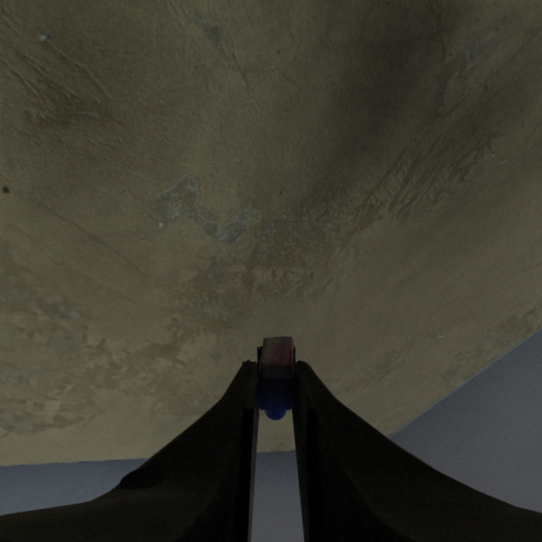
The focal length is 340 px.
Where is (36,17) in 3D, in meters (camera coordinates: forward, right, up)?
(0.126, -0.087, 0.094)

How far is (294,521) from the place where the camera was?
493 millimetres

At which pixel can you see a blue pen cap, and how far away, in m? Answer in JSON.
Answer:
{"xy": [271, 394], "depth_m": 0.115}

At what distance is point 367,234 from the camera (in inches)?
9.45

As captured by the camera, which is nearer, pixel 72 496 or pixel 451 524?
pixel 451 524

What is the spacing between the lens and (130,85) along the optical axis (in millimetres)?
147

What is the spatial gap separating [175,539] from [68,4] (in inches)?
6.64

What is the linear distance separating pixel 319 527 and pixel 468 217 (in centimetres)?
24.0

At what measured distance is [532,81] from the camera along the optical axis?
0.189m

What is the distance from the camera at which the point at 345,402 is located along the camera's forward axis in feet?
1.420

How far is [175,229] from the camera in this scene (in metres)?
0.202

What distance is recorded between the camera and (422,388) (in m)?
0.458

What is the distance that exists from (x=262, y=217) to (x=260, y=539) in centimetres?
46.3

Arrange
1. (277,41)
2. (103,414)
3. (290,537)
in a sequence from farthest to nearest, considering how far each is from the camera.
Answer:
(290,537) → (103,414) → (277,41)

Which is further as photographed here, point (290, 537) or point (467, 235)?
point (290, 537)

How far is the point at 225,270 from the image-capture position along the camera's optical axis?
23.3 cm

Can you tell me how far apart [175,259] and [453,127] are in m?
0.184

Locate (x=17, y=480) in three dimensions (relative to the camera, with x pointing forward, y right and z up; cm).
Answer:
(38.5, -28.7, -23.7)
